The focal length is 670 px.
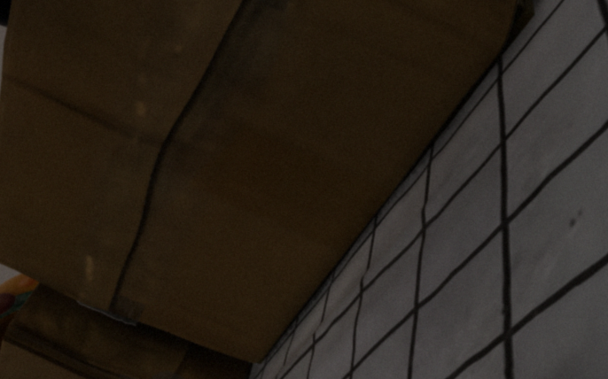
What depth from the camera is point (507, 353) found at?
0.16 meters

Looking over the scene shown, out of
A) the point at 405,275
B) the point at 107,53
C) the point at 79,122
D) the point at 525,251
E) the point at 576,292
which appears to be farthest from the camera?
the point at 79,122

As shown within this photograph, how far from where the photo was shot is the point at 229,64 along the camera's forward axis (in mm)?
273

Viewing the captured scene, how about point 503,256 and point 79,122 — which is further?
point 79,122

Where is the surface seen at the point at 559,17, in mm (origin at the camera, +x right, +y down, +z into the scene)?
(83, -56, 227)

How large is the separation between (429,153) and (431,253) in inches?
2.65

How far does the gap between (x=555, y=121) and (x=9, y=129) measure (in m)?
0.24

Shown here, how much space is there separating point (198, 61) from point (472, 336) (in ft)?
0.50

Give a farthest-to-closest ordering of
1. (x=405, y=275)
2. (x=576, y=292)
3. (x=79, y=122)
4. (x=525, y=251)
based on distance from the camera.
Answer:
(x=79, y=122) > (x=405, y=275) > (x=525, y=251) > (x=576, y=292)

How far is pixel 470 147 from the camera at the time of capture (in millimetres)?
250

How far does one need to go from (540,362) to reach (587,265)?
24mm

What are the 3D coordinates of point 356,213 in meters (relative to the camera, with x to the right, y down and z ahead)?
(0.025, 0.012, 0.320)

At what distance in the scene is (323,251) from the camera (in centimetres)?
34.0

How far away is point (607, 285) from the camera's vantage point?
0.14 meters

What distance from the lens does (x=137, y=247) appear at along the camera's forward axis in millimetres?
360

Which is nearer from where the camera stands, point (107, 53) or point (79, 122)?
point (107, 53)

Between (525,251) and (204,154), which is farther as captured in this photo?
(204,154)

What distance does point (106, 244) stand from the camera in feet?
1.17

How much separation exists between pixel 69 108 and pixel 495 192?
19.0 cm

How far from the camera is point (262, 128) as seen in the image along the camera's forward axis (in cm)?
29.3

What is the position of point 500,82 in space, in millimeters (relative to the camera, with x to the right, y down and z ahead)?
(71, -39, 251)

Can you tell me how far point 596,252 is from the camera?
0.15 m

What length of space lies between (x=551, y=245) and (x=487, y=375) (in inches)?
1.39
